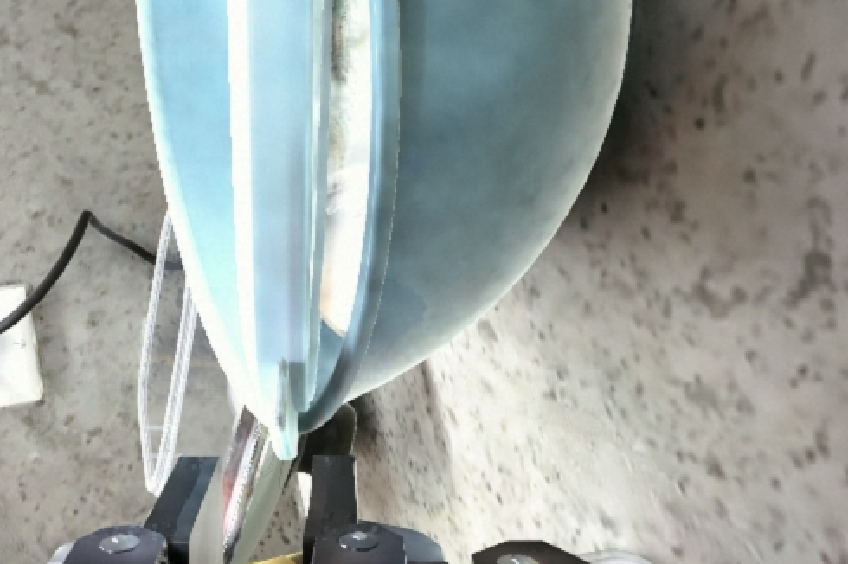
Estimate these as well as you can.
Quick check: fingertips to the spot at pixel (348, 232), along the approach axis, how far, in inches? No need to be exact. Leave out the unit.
6
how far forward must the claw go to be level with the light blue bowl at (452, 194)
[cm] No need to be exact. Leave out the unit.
1
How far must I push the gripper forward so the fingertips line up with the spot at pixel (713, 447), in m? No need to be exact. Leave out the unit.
0.06
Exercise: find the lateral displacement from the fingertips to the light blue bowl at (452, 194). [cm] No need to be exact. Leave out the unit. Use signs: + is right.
3
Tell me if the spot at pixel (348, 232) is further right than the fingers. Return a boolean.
True
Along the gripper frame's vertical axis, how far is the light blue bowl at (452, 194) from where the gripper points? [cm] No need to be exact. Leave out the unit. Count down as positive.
-5
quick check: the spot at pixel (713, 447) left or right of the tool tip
right
